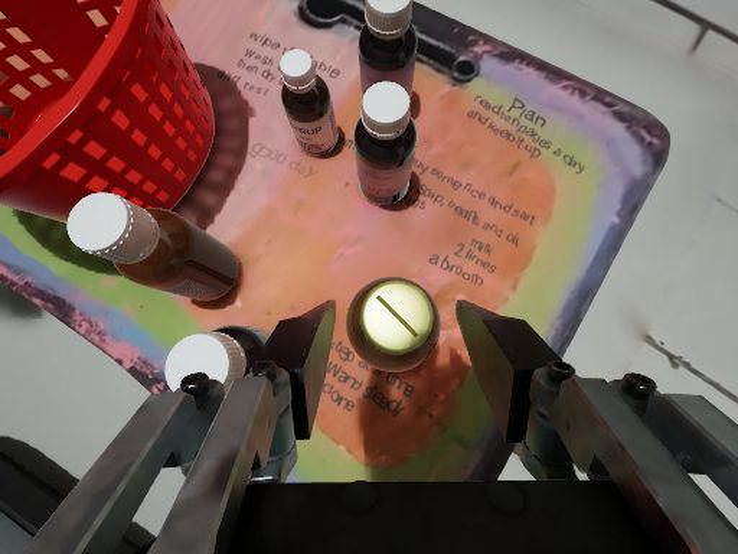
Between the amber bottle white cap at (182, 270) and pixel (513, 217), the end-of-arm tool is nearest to the amber bottle white cap at (182, 270).
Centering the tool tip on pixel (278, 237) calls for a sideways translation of 0.089 m left.
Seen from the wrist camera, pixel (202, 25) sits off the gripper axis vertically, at 0.179 m up.
